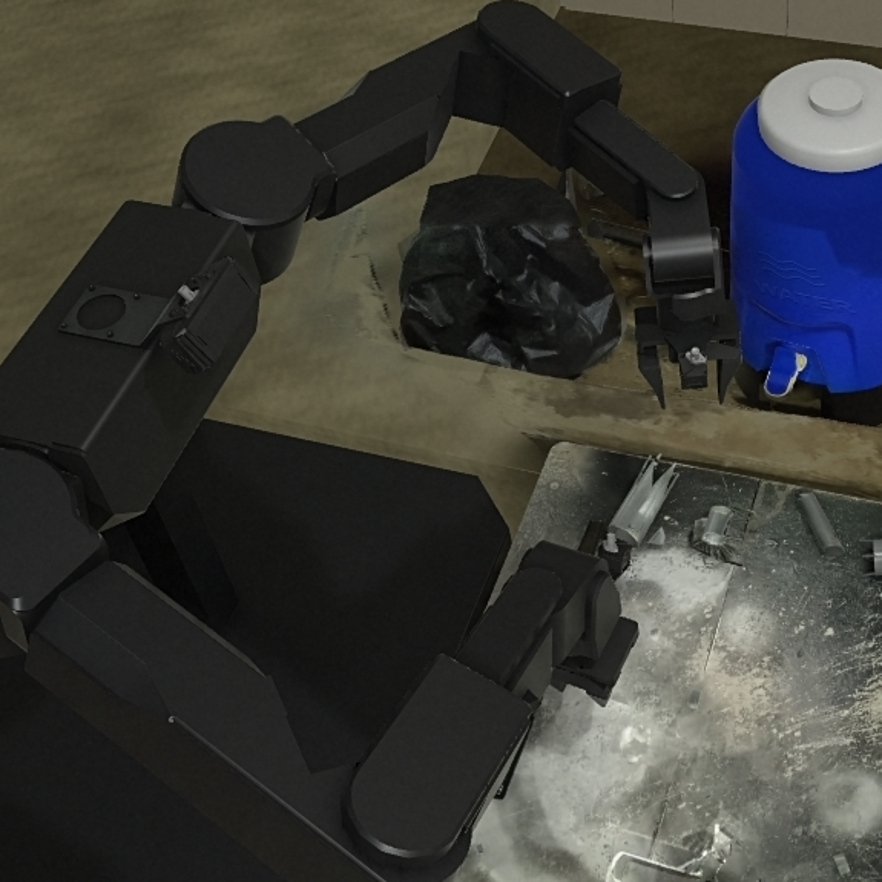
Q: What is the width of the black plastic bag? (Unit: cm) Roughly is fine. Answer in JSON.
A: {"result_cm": 27}
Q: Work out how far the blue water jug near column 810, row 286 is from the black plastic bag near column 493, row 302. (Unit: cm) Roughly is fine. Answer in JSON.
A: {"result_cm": 40}
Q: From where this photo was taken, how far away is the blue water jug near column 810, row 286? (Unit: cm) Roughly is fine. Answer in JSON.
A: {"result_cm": 171}
